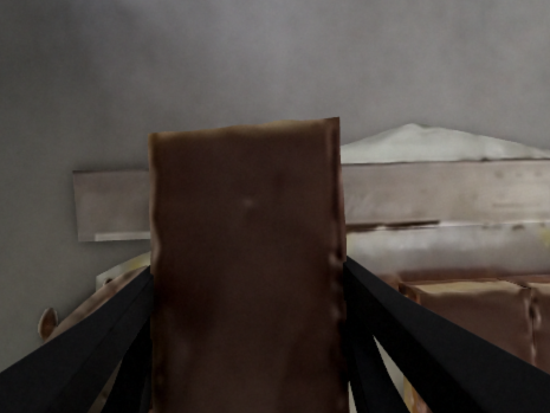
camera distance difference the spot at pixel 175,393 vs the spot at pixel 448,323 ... 1 inch
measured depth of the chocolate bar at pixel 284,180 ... 4 inches
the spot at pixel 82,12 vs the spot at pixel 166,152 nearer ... The spot at pixel 166,152
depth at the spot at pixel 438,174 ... 8 inches
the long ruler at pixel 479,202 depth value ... 8 inches
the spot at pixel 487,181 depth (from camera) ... 8 inches
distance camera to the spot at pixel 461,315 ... 7 inches
